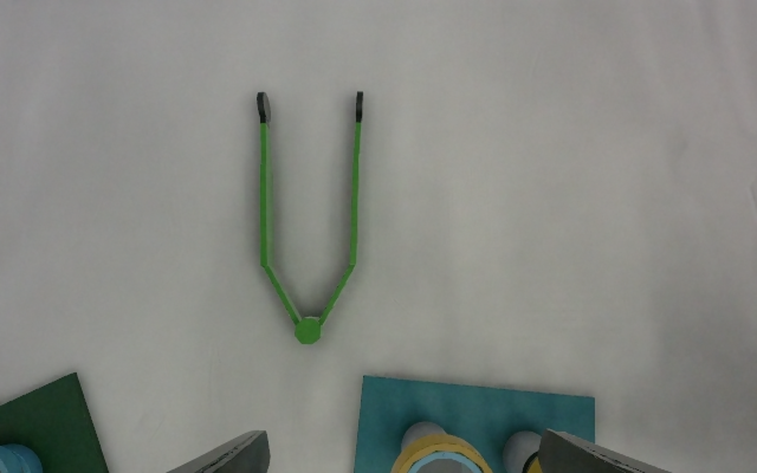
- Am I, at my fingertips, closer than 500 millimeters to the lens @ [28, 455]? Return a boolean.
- true
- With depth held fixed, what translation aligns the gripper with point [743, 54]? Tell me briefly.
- Slide 271 millimeters right and 87 millimeters up.
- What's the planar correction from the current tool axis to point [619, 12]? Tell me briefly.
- 178 millimeters right and 117 millimeters up should do it.
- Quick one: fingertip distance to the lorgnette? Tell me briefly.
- I estimate 86 millimeters.
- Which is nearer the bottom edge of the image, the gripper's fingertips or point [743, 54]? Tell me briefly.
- The gripper's fingertips are nearer the bottom of the image than point [743, 54].
